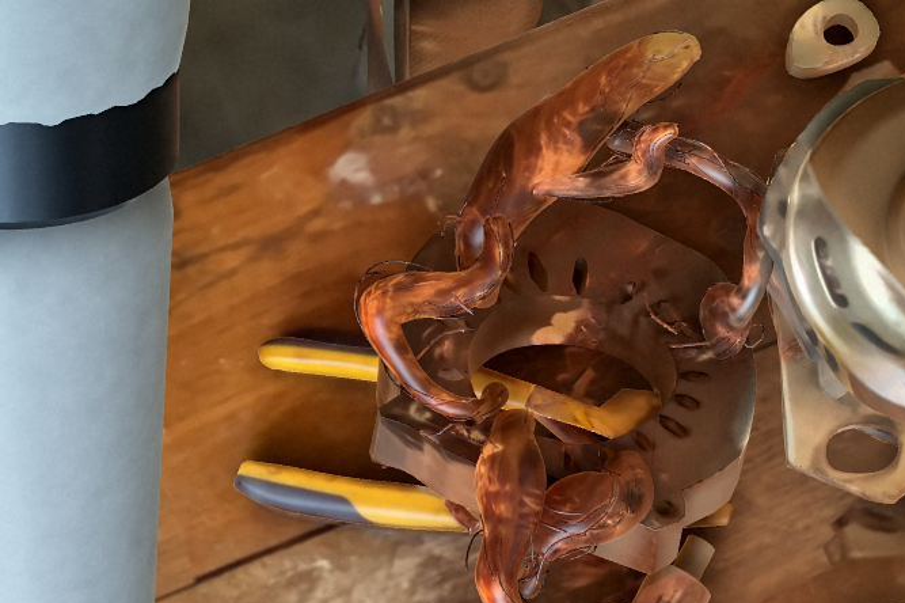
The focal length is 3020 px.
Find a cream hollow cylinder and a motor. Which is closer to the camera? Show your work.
Cream hollow cylinder: pixel (864, 27), depth ≈ 102.1 cm
Motor: pixel (883, 205), depth ≈ 92.4 cm
Compare the depths: 92.4 < 102.1
Answer: motor
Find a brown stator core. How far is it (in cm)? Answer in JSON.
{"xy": [529, 253], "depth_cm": 98.8}
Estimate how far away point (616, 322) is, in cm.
98.6
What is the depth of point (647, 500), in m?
0.932
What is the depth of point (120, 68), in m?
0.542
